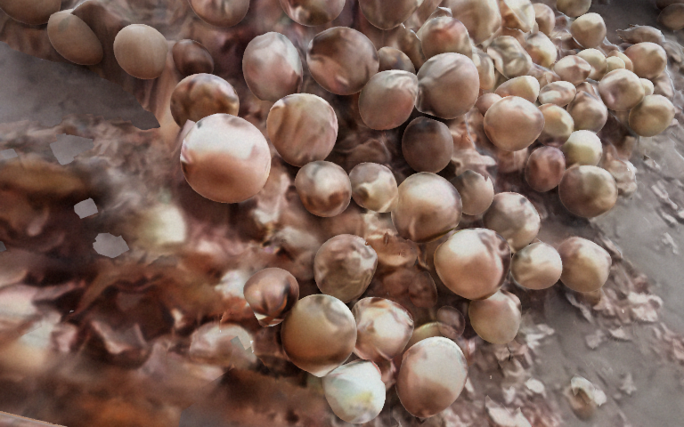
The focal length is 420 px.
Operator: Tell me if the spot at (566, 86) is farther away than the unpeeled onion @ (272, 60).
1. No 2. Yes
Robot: 2.
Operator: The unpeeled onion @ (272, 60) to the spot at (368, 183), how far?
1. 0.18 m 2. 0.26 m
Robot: 1.
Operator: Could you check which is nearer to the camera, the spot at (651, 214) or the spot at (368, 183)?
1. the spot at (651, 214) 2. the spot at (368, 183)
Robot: 2.
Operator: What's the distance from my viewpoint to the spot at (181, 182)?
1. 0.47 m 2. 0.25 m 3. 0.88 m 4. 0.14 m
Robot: 1.
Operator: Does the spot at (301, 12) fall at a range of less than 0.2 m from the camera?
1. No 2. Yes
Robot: 1.
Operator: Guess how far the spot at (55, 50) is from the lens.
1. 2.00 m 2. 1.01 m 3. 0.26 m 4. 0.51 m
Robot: 4.
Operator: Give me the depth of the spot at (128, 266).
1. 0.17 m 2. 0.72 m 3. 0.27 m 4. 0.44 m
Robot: 4.
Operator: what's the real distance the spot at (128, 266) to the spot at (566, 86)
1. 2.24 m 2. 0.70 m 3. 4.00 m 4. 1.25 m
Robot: 2.
